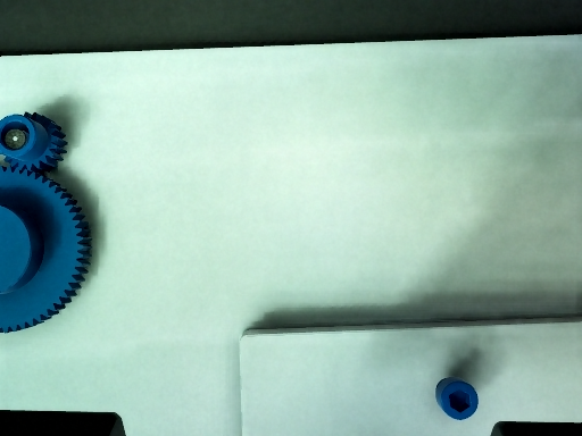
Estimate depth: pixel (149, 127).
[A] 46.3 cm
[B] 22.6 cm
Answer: B
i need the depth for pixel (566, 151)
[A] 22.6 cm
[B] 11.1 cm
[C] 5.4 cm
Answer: A
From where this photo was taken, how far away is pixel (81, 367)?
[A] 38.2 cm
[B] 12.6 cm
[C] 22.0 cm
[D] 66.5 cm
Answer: C
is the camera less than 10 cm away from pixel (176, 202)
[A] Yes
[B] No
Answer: B
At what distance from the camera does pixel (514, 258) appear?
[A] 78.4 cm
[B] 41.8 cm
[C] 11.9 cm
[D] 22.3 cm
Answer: D
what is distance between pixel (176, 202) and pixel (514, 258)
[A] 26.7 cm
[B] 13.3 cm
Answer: B
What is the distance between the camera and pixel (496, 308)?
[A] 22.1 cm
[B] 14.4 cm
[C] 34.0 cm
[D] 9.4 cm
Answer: A
